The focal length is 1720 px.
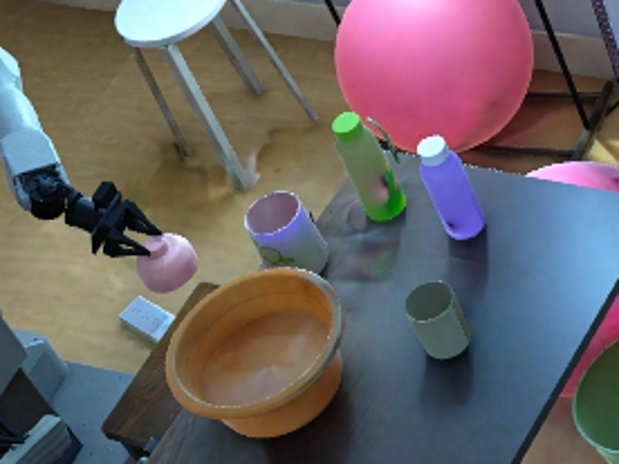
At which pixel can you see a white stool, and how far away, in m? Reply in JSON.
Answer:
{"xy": [189, 5], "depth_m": 4.176}

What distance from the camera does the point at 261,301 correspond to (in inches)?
110.63

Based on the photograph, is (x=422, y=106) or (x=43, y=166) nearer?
(x=43, y=166)

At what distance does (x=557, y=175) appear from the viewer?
333.4 cm

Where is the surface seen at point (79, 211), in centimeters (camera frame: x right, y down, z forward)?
(-40.4, -3.5, 304.2)

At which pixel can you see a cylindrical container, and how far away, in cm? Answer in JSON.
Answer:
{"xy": [274, 214], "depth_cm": 293.6}

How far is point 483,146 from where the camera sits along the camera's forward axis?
410.6cm

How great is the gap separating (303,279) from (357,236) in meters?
0.231

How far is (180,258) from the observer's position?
3.034 metres

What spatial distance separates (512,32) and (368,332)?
1.339m

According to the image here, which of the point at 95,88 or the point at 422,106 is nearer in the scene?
the point at 422,106

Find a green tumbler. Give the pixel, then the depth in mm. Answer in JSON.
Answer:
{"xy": [433, 328], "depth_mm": 2623}

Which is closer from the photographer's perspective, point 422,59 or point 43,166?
point 43,166

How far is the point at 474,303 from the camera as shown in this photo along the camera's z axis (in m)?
2.740

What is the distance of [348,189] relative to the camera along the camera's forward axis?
3.038 m

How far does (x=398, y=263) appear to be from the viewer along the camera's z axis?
2866mm

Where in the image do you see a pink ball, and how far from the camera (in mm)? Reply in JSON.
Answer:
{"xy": [433, 39], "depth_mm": 3841}

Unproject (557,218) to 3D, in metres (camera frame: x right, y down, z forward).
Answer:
(0.404, -0.022, 2.801)

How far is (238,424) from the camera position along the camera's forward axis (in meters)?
2.676

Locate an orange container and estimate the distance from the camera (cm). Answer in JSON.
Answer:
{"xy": [241, 350], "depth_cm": 278.7}

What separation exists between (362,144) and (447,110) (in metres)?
1.087

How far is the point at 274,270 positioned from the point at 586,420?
0.733 meters
